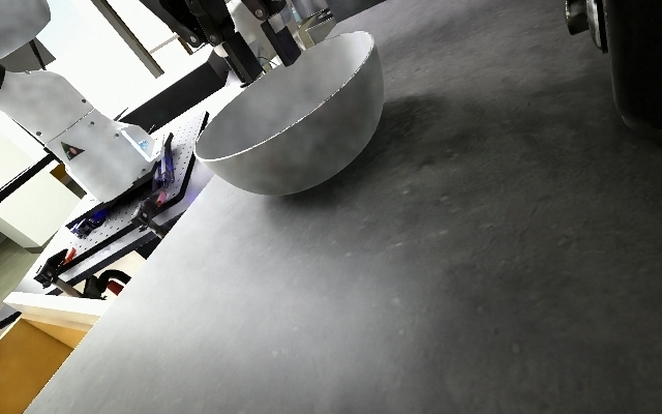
### need distance the white bowl at (281,110) to the surface at (205,99)
Answer in a sentence.
The segment joining the white bowl at (281,110) and the surface at (205,99) has a length of 92.3 cm.

### How do the surface at (574,127) and the white bowl at (281,110) compare, which is closer to the camera? Answer in a sentence.
Between the surface at (574,127) and the white bowl at (281,110), the one closer to the camera is the surface at (574,127).

### Report the point-to-point distance between the surface at (536,75) and the surface at (412,88). Answer in a sentence.
In the real scene, the surface at (536,75) and the surface at (412,88) are separated by 10.9 cm, point to point.

### Which has the larger distance to the camera, the surface at (115,362) or the surface at (384,370)? Answer in a sentence.
Comparing the surface at (115,362) with the surface at (384,370), the object at greater depth is the surface at (115,362).

### Could you estimate how far the surface at (205,99) is from the camera? Answer in a sentence.
In this image, the depth of the surface at (205,99) is roughly 121.3 cm.

